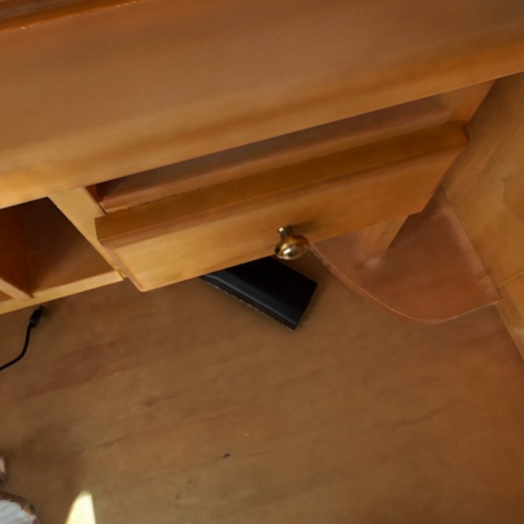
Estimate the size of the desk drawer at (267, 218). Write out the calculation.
Physical size ≈ 20.5 cm
Opposite edges: (114, 260), (451, 168)
Size in the image = sqrt((451 - 114)^2 + (260 - 168)^2) = 349 px
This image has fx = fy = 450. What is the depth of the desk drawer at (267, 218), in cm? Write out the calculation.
Depth = focal length * physical size / size in the image = 450 * 20.5 / 349 = 26.4 cm
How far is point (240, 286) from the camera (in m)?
0.443
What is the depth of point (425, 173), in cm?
26.9
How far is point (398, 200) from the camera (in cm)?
29.4
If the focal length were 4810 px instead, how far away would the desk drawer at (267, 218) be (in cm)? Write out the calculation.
Depth = focal length * physical size / size in the image = 4810 * 20.5 / 349 = 282.5 cm
